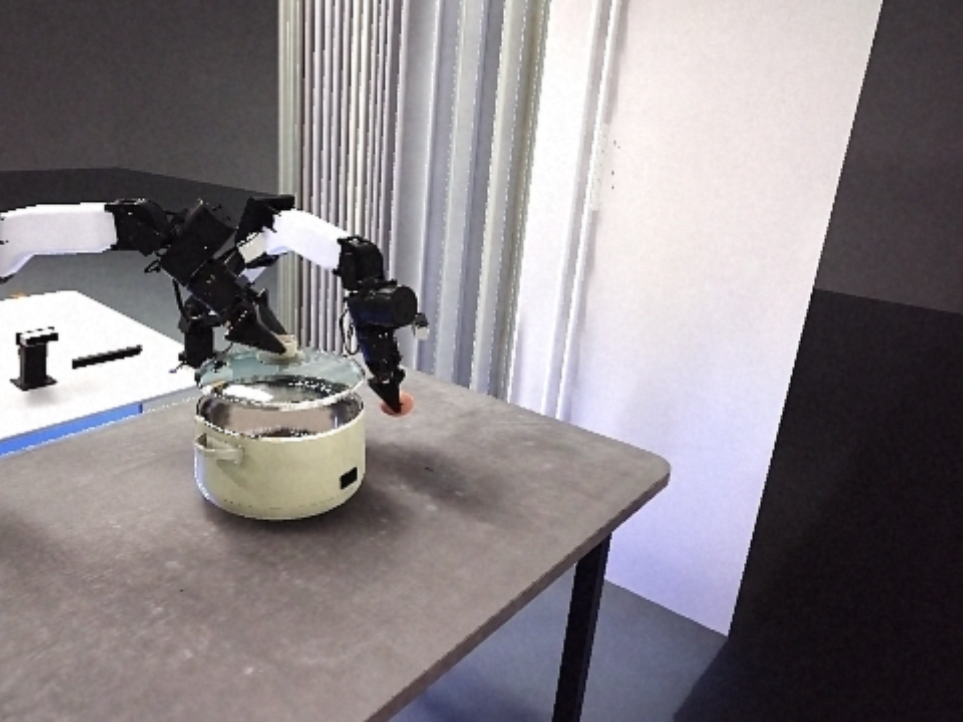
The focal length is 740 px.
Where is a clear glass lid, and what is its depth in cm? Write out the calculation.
Position in the image: (251, 386)
Edges: (194, 372), (365, 372)
Size in pixels = 365 - 194 = 171 px
Physical size ≈ 23.8 cm
Depth = focal length * physical size / size in pixels = 740 * 23.8 / 171 = 103.0 cm
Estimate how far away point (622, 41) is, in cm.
182.1
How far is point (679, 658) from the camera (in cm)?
188.8
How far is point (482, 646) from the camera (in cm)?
189.7
